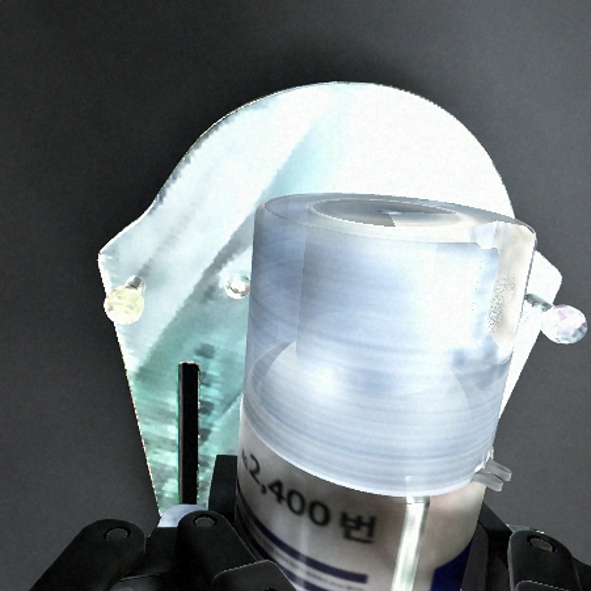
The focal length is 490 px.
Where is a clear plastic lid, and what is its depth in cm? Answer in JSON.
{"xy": [350, 385], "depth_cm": 9.0}
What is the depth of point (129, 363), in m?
0.210
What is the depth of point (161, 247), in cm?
19.3
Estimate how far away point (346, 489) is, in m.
0.096
